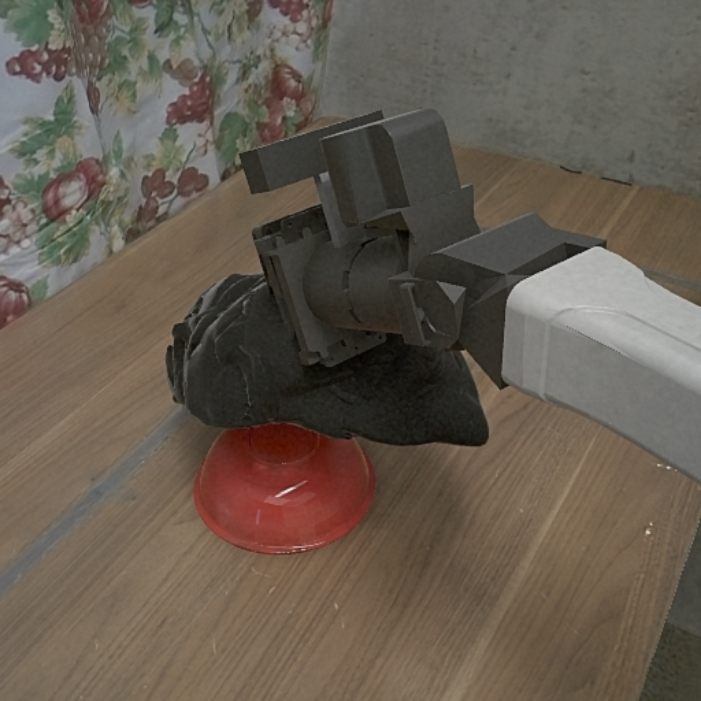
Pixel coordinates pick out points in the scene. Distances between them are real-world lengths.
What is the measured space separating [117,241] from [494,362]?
2.643 ft

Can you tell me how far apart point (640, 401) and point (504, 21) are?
3.253 ft

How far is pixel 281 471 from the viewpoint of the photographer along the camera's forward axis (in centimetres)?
72.0

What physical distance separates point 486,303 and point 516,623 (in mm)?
360

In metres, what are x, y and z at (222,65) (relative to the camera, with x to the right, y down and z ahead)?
(-0.175, -0.390, 1.184)

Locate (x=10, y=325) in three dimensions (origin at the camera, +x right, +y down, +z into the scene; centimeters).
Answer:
(-38.2, -2.8, 97.3)

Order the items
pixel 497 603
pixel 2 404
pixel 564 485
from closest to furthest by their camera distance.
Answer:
1. pixel 497 603
2. pixel 564 485
3. pixel 2 404

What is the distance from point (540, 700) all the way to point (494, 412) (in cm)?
30.3

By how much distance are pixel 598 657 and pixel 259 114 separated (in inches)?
37.50

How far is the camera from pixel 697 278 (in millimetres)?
1040

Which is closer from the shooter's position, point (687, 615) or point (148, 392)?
point (148, 392)

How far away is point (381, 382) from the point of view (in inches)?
23.59

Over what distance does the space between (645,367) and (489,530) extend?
418 millimetres

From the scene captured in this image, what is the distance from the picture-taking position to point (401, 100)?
1367mm

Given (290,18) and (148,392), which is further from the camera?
(290,18)

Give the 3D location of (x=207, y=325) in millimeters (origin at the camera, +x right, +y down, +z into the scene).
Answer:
(-111, -20, 671)

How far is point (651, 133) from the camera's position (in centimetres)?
118.8

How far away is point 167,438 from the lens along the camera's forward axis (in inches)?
32.51

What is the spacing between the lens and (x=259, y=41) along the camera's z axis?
1.26 metres

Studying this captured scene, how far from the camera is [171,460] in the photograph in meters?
0.80

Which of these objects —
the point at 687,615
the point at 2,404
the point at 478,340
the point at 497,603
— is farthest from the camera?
the point at 687,615

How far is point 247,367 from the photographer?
607mm

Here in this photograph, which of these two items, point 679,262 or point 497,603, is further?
point 679,262
